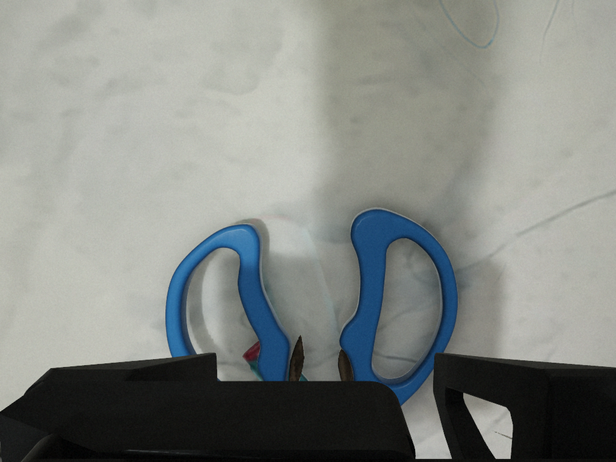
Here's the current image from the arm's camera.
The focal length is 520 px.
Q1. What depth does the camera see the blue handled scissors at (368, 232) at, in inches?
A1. That's 8.4 in.

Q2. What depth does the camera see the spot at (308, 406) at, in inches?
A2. That's 3.5 in.

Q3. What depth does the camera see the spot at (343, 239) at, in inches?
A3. That's 9.1 in.

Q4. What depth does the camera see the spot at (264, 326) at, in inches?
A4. That's 8.6 in.

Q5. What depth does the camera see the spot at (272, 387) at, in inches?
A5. That's 3.8 in.

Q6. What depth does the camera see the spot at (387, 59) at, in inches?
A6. That's 8.3 in.

